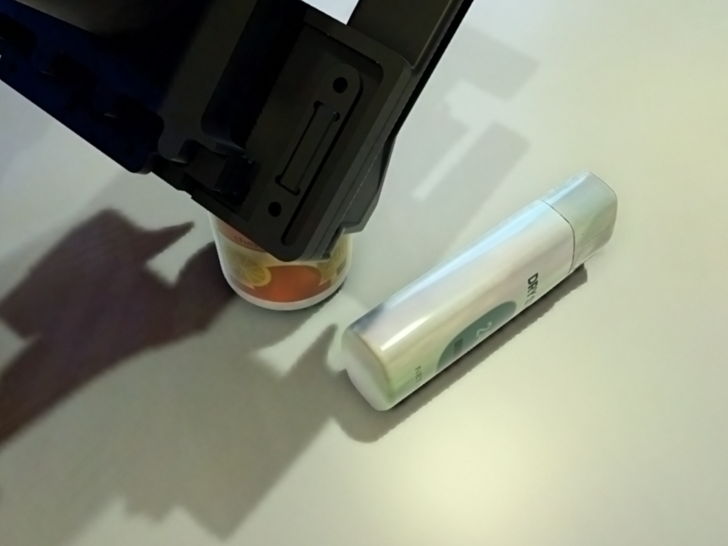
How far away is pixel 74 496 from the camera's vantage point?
22.9cm

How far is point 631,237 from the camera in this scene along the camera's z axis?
0.991 ft

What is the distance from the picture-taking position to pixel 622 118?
1.133ft

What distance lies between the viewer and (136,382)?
253 millimetres

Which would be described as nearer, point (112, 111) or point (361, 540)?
point (112, 111)

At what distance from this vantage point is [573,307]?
280 millimetres

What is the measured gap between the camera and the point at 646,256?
29.6 centimetres

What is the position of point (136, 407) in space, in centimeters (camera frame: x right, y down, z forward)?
(-8.4, 5.0, 24.8)

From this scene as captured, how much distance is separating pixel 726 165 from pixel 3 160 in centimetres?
34.7

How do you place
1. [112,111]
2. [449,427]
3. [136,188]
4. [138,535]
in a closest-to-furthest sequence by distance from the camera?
[112,111], [138,535], [449,427], [136,188]

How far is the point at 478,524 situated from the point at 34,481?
0.155 metres

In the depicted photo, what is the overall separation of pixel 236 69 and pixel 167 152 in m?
0.022

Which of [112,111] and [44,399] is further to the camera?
[44,399]

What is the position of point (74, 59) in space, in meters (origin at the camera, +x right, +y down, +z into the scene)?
(-0.065, -0.048, 0.153)

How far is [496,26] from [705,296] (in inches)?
7.64

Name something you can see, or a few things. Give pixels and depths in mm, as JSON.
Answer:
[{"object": "white container", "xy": [440, 314], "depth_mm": 224}]

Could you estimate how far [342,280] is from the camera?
0.276 metres

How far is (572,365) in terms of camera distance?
0.868 feet
